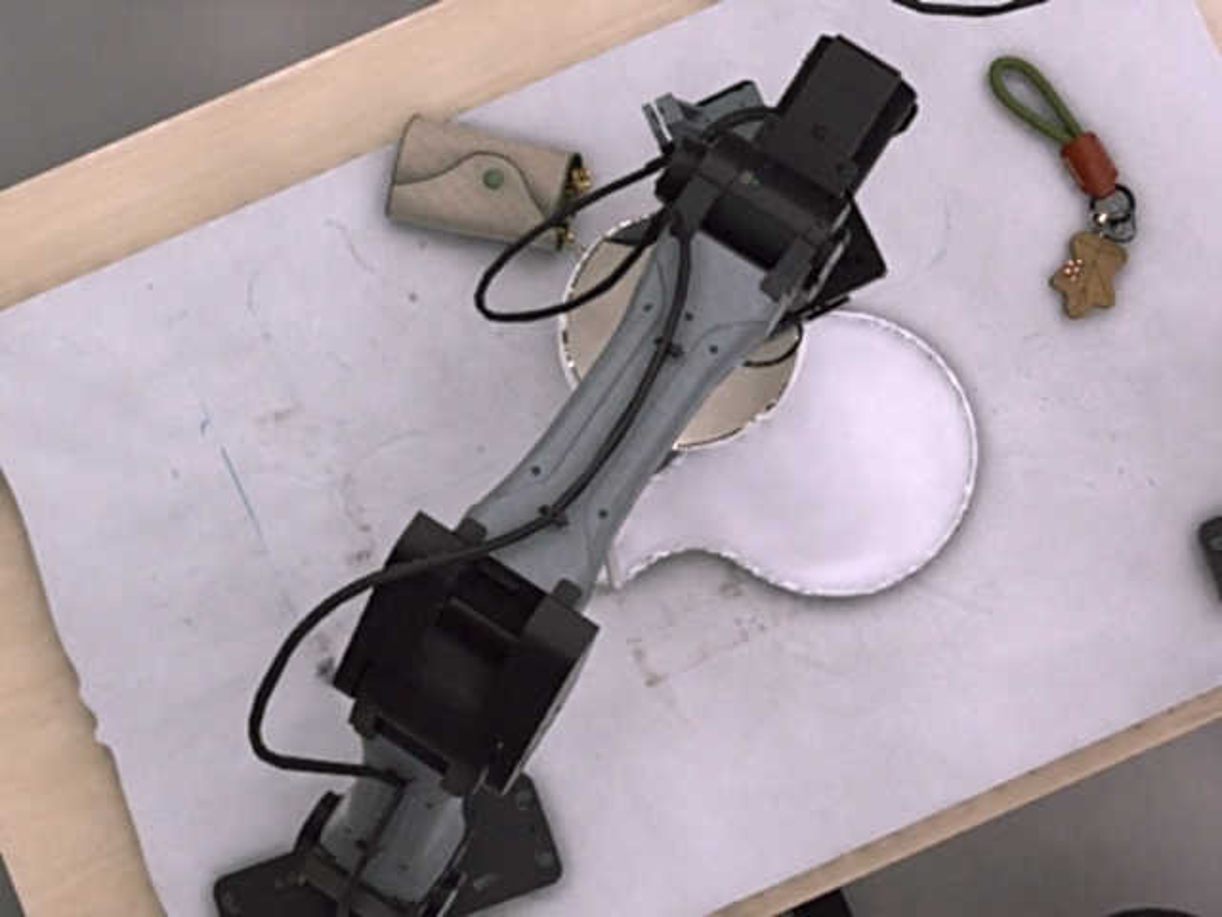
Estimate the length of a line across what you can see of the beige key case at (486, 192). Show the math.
True size ≈ 6.1 cm
Opposite edges: (477, 234), (500, 137)
Size in pixels = √((500 − 477)² + (234 − 137)²) = 100 px
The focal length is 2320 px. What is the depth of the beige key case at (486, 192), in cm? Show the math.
Depth = focal length × true size / size in pixels = 2320 × 6.1 / 100 = 141.5 cm
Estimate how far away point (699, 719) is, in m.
1.38
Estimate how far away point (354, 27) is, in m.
2.09
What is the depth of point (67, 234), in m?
1.45
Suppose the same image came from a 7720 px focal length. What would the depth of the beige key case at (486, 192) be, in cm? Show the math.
Depth = focal length × true size / size in pixels = 7720 × 6.1 / 100 = 470.9 cm
